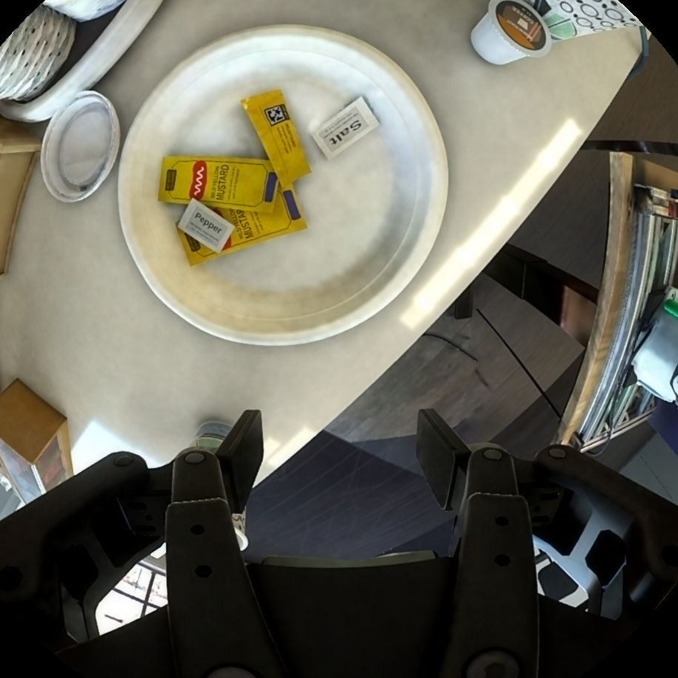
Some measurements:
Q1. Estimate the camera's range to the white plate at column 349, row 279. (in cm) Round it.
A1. 21

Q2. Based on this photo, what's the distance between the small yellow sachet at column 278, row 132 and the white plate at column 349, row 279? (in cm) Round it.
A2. 11

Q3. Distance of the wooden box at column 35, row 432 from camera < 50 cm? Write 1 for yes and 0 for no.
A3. 1

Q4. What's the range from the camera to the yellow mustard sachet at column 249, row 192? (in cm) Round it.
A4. 17

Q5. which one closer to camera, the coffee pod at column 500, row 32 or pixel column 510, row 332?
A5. coffee pod at column 500, row 32

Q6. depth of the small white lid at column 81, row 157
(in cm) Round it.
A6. 14

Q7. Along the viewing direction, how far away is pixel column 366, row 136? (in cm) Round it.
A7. 16

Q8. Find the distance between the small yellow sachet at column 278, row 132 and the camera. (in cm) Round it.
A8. 15

